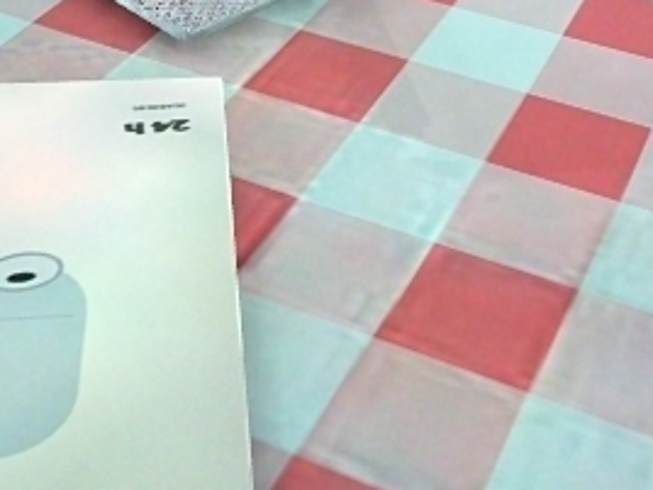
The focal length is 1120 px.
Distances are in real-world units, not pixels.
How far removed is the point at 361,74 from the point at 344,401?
13.7 centimetres

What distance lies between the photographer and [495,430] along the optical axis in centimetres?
25.5

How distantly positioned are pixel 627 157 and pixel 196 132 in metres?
0.134

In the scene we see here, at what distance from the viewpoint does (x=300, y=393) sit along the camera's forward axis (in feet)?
0.857

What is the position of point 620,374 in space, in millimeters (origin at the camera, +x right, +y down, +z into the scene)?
(70, 31, 269)

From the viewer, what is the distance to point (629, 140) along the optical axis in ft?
1.114

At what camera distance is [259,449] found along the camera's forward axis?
0.817 feet

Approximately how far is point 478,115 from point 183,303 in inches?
5.75

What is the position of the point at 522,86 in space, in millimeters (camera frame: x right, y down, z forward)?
(64, -51, 360)

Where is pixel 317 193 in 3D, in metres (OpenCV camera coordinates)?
(-0.002, -0.015, 0.316)

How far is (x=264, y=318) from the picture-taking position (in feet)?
0.915

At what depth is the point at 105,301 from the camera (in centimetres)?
23.4

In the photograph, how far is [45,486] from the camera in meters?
0.200

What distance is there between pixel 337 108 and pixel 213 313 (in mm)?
131

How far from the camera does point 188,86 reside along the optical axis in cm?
29.4

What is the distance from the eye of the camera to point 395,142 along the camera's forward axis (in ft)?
1.099
